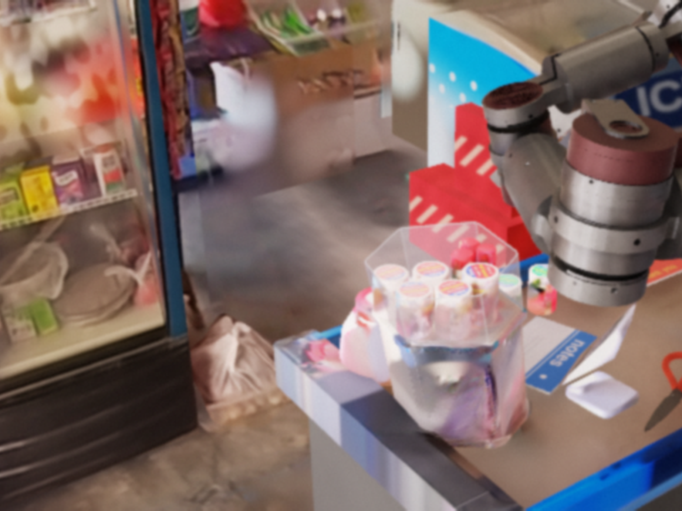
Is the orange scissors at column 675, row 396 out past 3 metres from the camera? No
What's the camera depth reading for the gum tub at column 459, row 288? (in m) Maybe 1.45 metres.
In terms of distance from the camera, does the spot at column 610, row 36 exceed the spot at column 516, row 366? No
